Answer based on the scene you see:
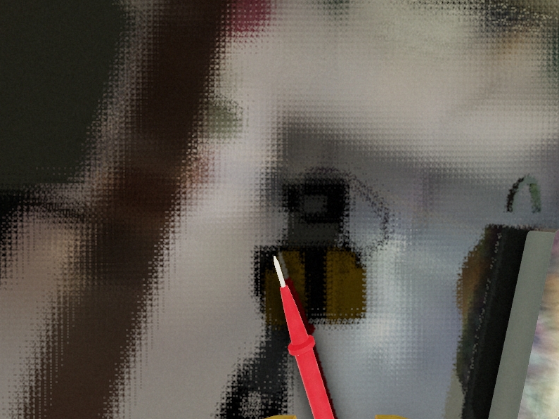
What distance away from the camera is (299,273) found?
124mm

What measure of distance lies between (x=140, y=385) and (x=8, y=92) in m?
0.134

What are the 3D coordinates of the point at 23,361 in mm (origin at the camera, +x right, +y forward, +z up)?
(-96, 138, -60)

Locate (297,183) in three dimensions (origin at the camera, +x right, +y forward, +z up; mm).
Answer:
(11, 126, 11)

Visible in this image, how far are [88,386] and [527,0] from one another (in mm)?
261

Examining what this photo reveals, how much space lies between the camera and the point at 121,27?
5.46 inches

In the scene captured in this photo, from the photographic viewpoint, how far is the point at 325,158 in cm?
12.4

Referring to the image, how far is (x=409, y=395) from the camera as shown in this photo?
4.57 inches

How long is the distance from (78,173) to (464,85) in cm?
17.5

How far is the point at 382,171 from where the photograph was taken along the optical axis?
0.120m

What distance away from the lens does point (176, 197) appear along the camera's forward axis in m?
0.133

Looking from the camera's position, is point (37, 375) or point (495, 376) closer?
point (495, 376)

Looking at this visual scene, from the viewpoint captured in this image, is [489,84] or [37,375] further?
[37,375]

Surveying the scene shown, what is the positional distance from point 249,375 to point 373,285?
6.5 cm

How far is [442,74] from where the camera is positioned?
0.117 metres

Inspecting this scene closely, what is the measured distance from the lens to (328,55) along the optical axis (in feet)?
0.411

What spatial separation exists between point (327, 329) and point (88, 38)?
0.163m

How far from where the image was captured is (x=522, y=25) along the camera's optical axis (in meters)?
0.112

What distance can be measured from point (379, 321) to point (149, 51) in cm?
15.6

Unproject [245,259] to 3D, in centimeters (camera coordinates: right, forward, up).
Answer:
(-1.1, 12.8, -2.1)
